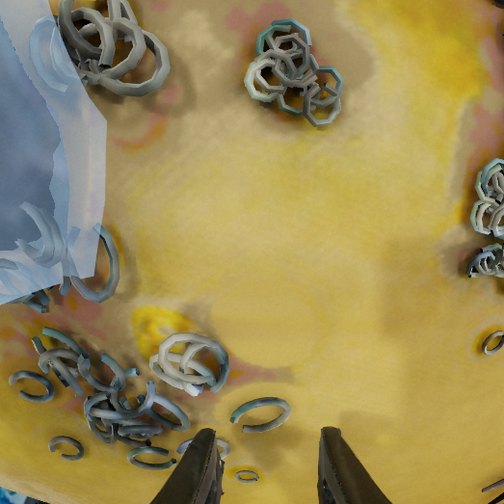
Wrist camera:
3 centimetres forward along the gripper axis — would that still leave it short of pixel x=362, y=233?
1: No
2: Yes
1
Is pixel x=447, y=430 left or right of the robot hand?
1: right
2: left
1
Along the direction of approach, how far does the open metal ring at x=252, y=428 lie ahead of the tips in cm?
0.9 centimetres.
Quick one: lateral offset from the jaws to the open metal ring at x=252, y=428 in cm?
Left: 0.5 centimetres.
Before grasping, in my camera's picture, do I need to go up or down to point straight at pixel x=362, y=233?
1: up
2: down
1
Side offset from my fingertips to pixel x=362, y=233?
1: right: 2.1 centimetres
2: left: 2.1 centimetres
1
how much further forward from the jaw tips to pixel x=447, y=430
Give it in cm.
1.3 centimetres.
Is pixel x=447, y=430 higher or lower than the gripper's aim point in the wrist camera, and by what distance in cm?
Down: 2.0 centimetres.
